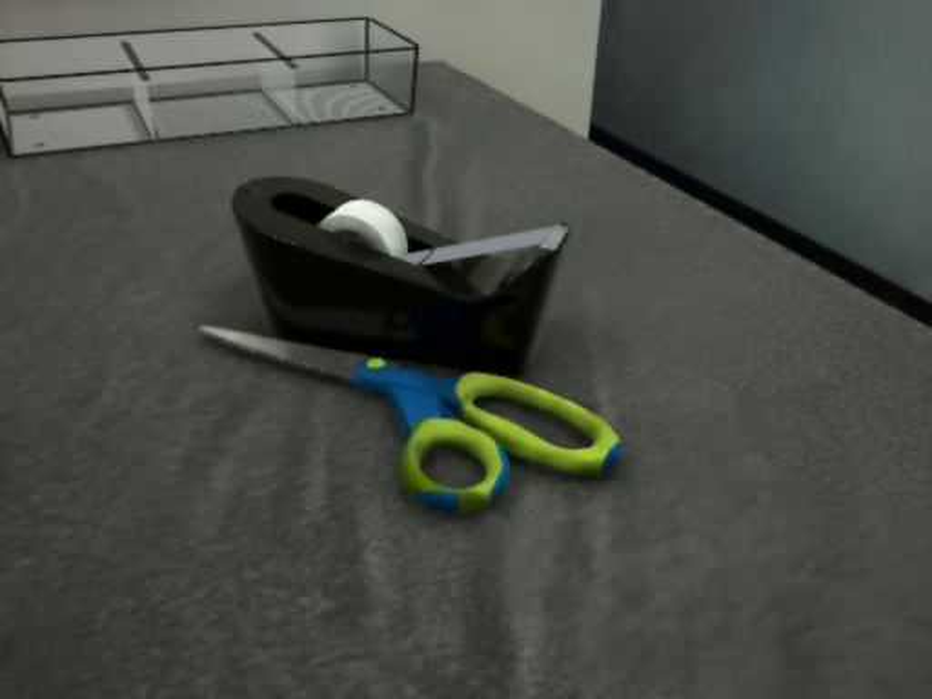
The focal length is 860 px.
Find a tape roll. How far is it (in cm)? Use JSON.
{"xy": [383, 226], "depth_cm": 39.6}
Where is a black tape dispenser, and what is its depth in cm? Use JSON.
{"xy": [499, 334], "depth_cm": 38.4}
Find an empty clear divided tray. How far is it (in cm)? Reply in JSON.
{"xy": [239, 73], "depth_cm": 65.9}
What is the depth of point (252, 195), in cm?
40.8
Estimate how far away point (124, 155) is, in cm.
64.2
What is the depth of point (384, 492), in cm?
33.1
